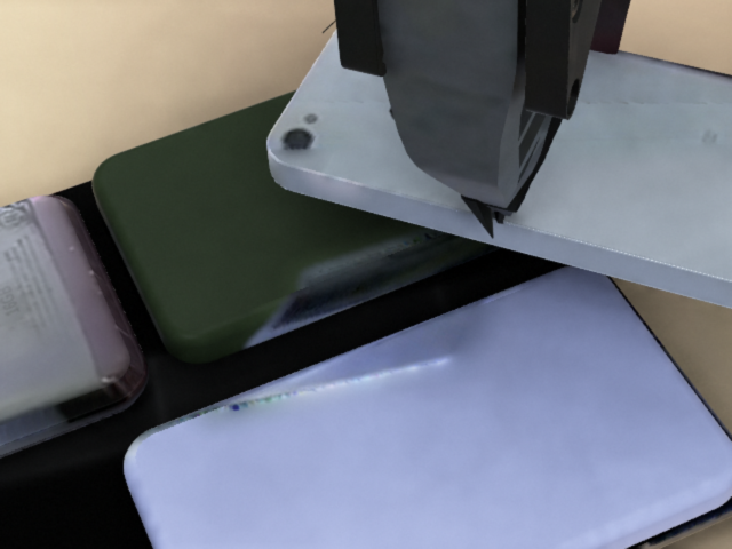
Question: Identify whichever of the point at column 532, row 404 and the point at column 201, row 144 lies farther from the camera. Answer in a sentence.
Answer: From the camera's viewpoint, the farther of the point at column 532, row 404 and the point at column 201, row 144 is the point at column 201, row 144.

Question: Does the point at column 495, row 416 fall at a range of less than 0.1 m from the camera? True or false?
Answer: false

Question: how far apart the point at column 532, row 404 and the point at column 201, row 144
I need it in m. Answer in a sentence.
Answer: Measured in 3D, the distance from the point at column 532, row 404 to the point at column 201, row 144 is 0.110 m.

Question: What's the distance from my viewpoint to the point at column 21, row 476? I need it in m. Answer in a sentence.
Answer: The point at column 21, row 476 appears at a camera distance of 0.328 m.

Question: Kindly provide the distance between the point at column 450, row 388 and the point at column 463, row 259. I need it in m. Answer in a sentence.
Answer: Measured in 3D, the distance from the point at column 450, row 388 to the point at column 463, row 259 is 0.042 m.

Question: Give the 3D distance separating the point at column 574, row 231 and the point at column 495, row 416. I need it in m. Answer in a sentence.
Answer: Taking depth into account, the point at column 574, row 231 and the point at column 495, row 416 are 0.041 m apart.

